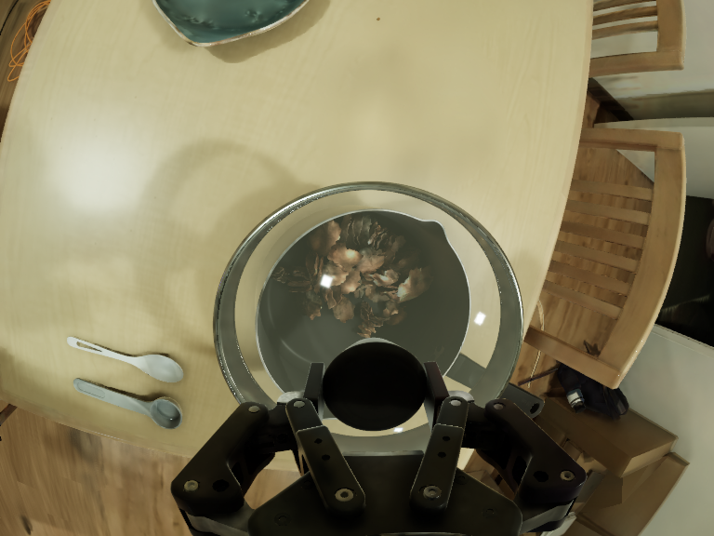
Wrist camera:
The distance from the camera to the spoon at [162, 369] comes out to 35.0 cm.
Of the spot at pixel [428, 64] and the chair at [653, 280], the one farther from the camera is the chair at [653, 280].
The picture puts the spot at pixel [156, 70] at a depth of 28.5 cm.
